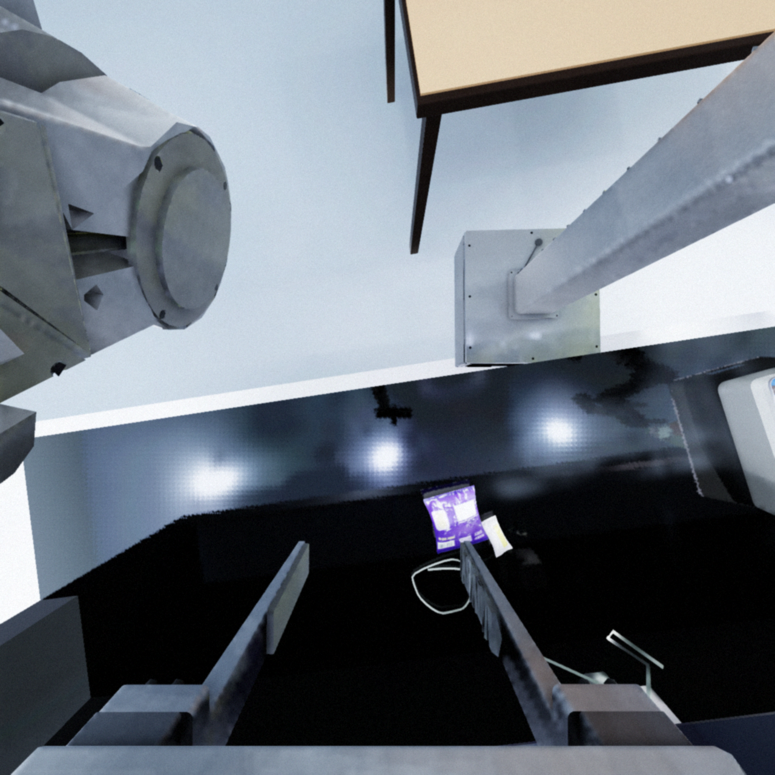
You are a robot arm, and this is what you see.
The side-to-side move that centers the gripper on the purple bag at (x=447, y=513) is 0.14 m right.
In the tool frame, the up-or-down offset from the tool line to the spot at (x=430, y=404) is 0.07 m up.
As shown by the wrist cam, the gripper reaches the spot at (x=427, y=419) in aim by moving up.
In this image, the spot at (x=409, y=412) sits on the gripper's right.
The approach depth from the fingertips to the purple bag is about 0.38 m.
The left/right gap between the gripper fingers and the spot at (x=430, y=404) measures 0.11 m right.
